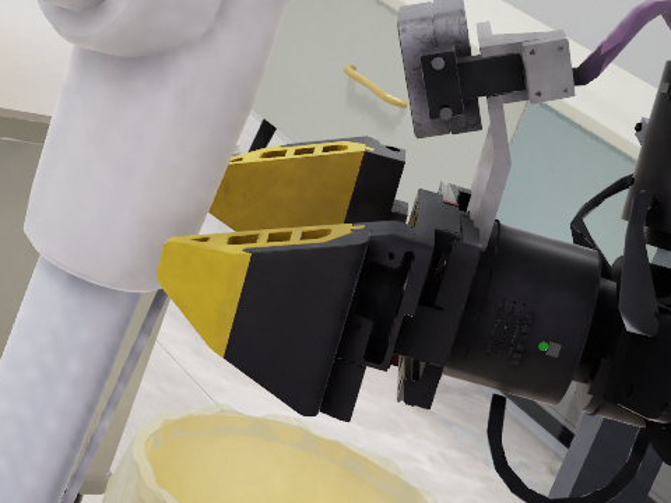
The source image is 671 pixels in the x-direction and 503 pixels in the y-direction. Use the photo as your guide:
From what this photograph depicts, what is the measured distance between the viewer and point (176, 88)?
586mm

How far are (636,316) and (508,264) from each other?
60 mm

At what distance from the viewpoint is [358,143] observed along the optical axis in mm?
685

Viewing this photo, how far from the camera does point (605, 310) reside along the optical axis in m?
0.62

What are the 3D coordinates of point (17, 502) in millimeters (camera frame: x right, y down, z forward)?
(-113, 89, 640)

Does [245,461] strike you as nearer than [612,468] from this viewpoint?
No

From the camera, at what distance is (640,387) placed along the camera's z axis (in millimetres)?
556

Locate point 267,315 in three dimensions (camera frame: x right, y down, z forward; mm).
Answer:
(-21, 20, 560)

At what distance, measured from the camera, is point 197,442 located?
4.520ft

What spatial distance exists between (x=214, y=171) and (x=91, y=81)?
52 millimetres

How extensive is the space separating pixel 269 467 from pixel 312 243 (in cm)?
87.4

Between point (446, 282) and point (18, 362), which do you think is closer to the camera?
point (446, 282)

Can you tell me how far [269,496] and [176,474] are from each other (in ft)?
0.28

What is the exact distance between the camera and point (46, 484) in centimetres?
64.2

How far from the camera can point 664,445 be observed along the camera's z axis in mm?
561

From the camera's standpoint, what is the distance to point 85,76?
1.954 feet

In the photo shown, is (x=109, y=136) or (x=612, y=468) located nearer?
(x=109, y=136)
